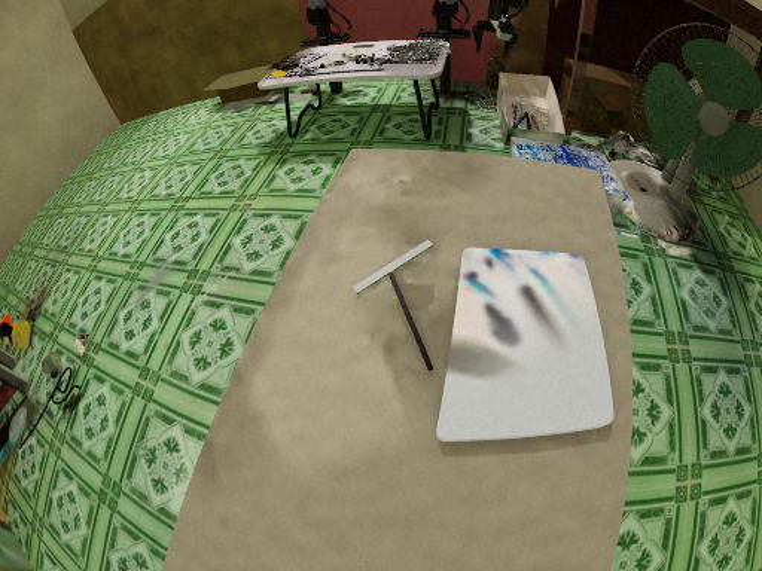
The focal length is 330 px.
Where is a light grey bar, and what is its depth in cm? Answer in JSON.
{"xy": [398, 262], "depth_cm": 47.1}
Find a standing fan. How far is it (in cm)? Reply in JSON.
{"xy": [652, 199], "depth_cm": 70.2}
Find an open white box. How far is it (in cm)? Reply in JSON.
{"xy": [532, 92], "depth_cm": 100.7}
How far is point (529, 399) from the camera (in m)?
0.327
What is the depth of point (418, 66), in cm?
81.0
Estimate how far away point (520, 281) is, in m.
0.410
